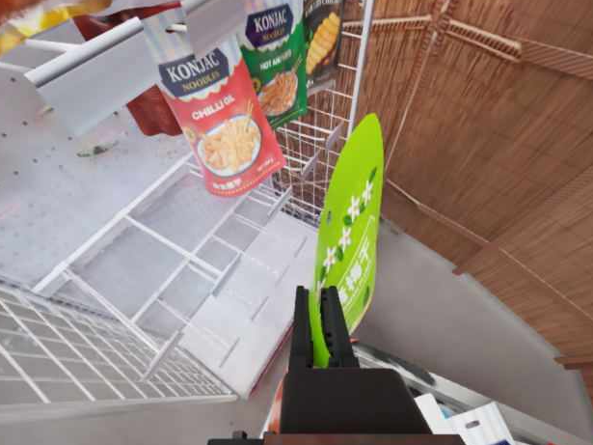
Point (70, 77) or point (70, 179): which one is farther away from the camera?
Options: point (70, 179) | point (70, 77)
point (70, 179)
Can you tell me whether the green plum packet @ (359, 199) or point (349, 129) is closer to the camera?
Options: point (349, 129) | the green plum packet @ (359, 199)
the green plum packet @ (359, 199)
Estimate how far from the lens the white wire rack @ (155, 241) is.
Options: 711 millimeters | 355 millimeters
711 millimeters
What's the depth of point (147, 198) in this frame?
Options: 5534 millimeters | 1233 millimeters | 2612 millimeters | 582 millimeters
582 millimeters
What's the camera's distance to point (152, 118)?
Options: 189 millimeters | 414 millimeters | 86 millimeters | 39 millimeters
414 millimeters
